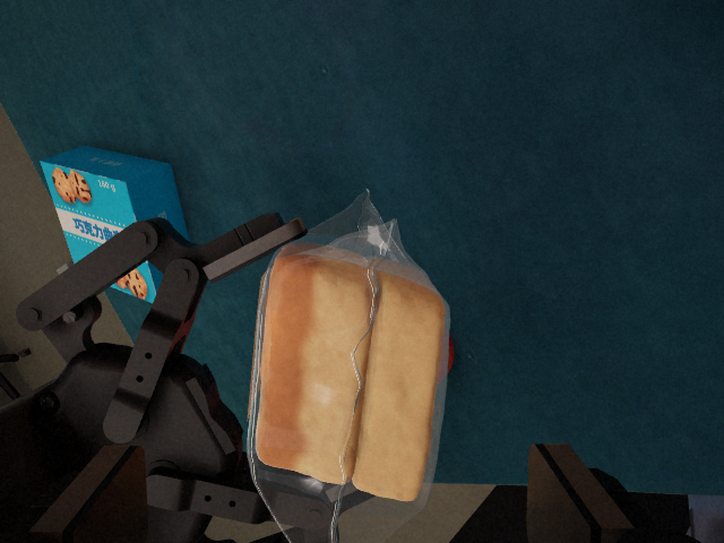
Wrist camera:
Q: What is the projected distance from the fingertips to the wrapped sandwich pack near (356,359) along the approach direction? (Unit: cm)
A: 5 cm
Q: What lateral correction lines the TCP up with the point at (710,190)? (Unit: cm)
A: right by 21 cm
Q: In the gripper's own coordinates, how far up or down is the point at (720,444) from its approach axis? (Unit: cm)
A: down by 12 cm
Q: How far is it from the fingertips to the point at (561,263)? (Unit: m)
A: 0.38 m
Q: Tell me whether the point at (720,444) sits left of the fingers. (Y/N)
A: N
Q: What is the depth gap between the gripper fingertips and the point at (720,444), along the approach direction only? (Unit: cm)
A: 31 cm
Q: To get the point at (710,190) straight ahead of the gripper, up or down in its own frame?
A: up
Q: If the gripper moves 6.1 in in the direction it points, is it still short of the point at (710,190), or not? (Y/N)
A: Y
